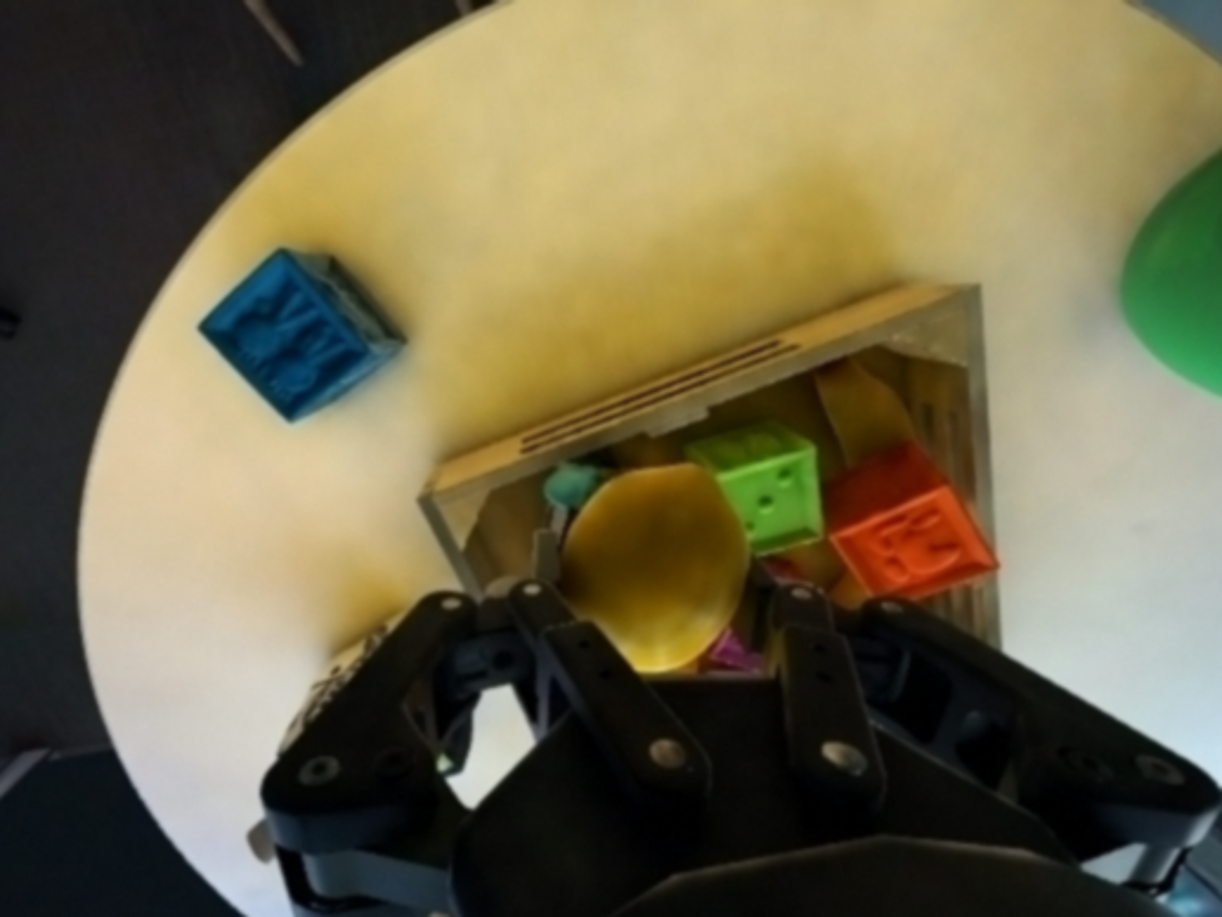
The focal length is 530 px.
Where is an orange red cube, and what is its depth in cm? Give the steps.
Pixel: (913, 532)
Endpoints: (862, 463), (938, 590)
Apparent size = √((938 − 862)² + (590 − 463)²) = 148 px
Physical size ≈ 7.4 cm
Distance = focal length × physical size / apparent size = 530 × 7.4 / 148 = 26.5 cm
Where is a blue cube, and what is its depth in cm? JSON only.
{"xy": [327, 334], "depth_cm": 23.7}
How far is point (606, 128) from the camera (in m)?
0.255
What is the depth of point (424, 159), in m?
0.256
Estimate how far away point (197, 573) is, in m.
0.338
